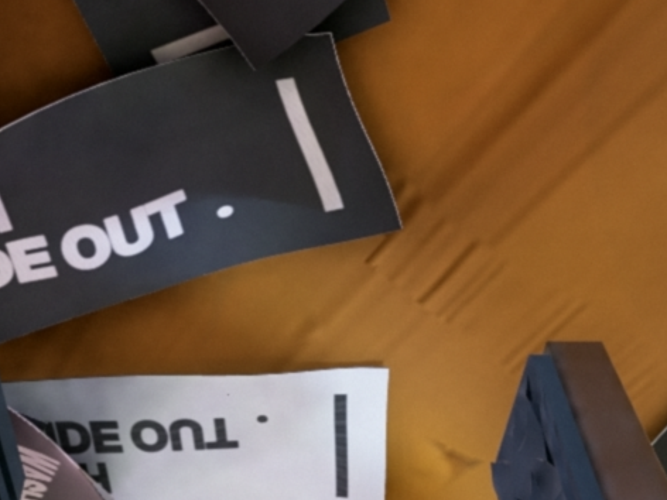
1. Estimate depth: the spot at pixel (558, 141). Report lengths in meters. No need to be exact.
Somewhere near 0.13 m.
2. How far back from the lens is the spot at pixel (52, 319) (meters)? No need to be exact.
Around 0.13 m.
3. Please tell me the depth of the spot at pixel (115, 43) as seen from the camera. Report lengths in meters. No need to be exact.
0.12 m or so.
4. What's the z-distance of the spot at pixel (181, 373) from the camera (meters)? No need to be exact.
About 0.16 m from the camera.
5. How far into the scene is the spot at pixel (72, 331), counting from the camera (meters)? No need to be exact.
The camera is 0.15 m from the spot at pixel (72, 331).
6. Would you say the spot at pixel (488, 334) lies more than 0.4 m from where the camera is? True or false?
False.
7. Can you tell how far the spot at pixel (266, 356) is from the camera (meters)? No need to be exact.
It's roughly 0.16 m from the lens.
8. How far is the spot at pixel (266, 356) away from the spot at pixel (115, 43) (meters)? No need to be exact.
Estimated: 0.06 m.
